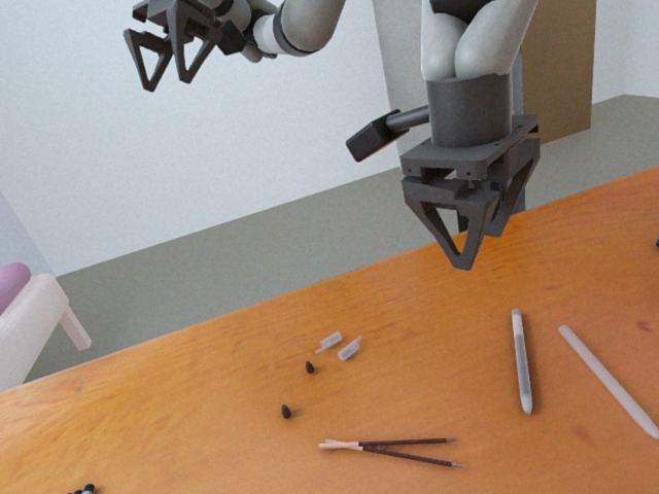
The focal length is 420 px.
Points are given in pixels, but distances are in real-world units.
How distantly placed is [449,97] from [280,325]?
1.186 ft

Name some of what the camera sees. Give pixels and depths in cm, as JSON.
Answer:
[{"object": "long thin stick", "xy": [361, 445], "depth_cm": 36.1}, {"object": "grey pen barrel", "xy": [522, 383], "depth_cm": 37.2}]

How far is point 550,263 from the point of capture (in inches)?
20.57

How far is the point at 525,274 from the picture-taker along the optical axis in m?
0.52

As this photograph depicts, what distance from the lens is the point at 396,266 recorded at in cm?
60.2

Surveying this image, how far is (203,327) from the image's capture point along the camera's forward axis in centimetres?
58.5

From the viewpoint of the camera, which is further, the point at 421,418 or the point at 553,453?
the point at 421,418

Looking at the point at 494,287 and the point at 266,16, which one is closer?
the point at 494,287

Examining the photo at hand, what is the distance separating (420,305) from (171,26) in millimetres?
448

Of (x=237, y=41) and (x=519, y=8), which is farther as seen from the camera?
(x=237, y=41)

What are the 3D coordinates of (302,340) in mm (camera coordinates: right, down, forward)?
(-33, 113, 510)

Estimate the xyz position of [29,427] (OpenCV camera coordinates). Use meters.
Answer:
(-0.350, 0.210, 0.492)

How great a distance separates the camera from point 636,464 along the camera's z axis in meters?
0.30

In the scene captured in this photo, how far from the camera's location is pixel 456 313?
485 millimetres

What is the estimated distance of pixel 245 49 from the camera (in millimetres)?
841

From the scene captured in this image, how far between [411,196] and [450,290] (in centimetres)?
24.5

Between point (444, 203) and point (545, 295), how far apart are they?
0.25m

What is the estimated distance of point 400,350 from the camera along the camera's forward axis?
0.46m
